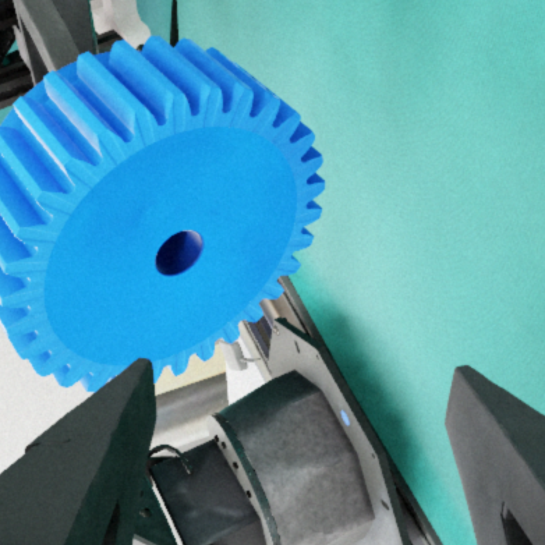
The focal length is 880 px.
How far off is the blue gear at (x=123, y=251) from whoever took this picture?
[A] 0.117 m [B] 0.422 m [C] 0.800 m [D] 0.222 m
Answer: [D] 0.222 m
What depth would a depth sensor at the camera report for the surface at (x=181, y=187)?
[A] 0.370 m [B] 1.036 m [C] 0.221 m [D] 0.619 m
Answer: [C] 0.221 m
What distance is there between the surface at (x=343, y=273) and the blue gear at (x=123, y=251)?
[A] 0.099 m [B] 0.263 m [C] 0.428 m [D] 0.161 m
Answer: [C] 0.428 m
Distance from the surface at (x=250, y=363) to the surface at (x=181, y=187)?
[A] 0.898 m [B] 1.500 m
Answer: [A] 0.898 m
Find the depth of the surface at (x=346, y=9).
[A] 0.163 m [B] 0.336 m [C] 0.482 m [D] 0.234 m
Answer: [C] 0.482 m
